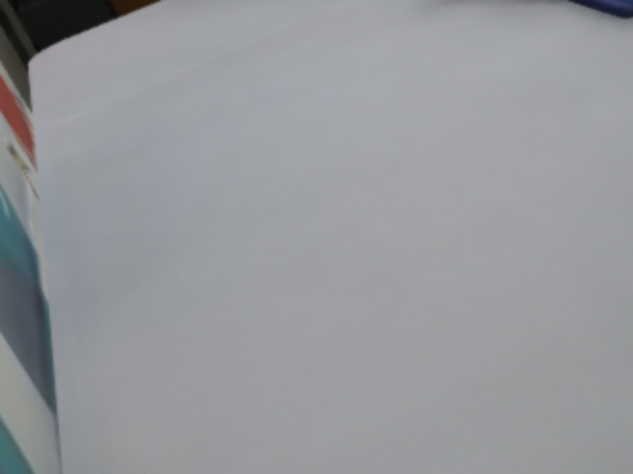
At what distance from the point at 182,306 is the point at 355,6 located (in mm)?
248

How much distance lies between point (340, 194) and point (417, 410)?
0.10 meters

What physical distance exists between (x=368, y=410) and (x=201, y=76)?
0.27 metres

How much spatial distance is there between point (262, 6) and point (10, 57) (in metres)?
0.23

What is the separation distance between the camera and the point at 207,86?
376mm

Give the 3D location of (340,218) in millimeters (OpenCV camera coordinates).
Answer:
(8, -6, 236)

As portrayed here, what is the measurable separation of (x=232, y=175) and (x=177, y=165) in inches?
1.36

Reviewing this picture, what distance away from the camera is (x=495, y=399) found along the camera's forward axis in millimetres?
157

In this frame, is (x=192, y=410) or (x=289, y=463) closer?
(x=289, y=463)

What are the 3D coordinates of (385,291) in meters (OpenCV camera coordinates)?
(0.019, 0.015, 0.199)

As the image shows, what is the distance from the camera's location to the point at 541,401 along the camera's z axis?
0.501 feet

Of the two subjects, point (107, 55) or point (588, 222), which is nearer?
point (588, 222)

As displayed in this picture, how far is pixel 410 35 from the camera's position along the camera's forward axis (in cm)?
34.9

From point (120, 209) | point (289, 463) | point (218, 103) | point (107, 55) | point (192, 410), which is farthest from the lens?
point (107, 55)

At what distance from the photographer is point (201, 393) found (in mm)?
190

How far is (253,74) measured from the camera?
0.37m

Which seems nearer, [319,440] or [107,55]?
[319,440]

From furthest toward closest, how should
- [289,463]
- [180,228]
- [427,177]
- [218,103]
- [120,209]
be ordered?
[218,103]
[120,209]
[180,228]
[427,177]
[289,463]

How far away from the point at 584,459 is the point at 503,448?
0.02m

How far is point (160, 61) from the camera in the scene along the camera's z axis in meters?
0.43

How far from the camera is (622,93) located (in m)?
0.24

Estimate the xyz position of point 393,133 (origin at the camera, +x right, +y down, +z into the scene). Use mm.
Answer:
(29, -39, 273)

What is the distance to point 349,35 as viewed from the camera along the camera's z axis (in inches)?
14.76
